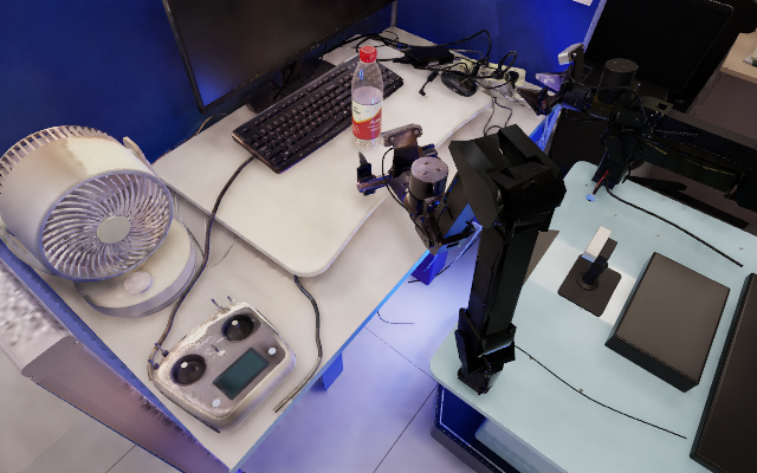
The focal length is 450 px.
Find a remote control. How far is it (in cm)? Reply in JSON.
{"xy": [228, 389], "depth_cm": 66.4}
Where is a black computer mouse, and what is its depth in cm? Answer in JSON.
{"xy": [457, 84], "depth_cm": 111.4}
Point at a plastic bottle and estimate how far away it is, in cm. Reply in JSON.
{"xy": [370, 130], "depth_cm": 94.3}
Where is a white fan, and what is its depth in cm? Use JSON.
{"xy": [124, 269], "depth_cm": 71.8}
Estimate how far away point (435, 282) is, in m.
1.717
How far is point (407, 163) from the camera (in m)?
0.780
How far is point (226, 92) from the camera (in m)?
0.860
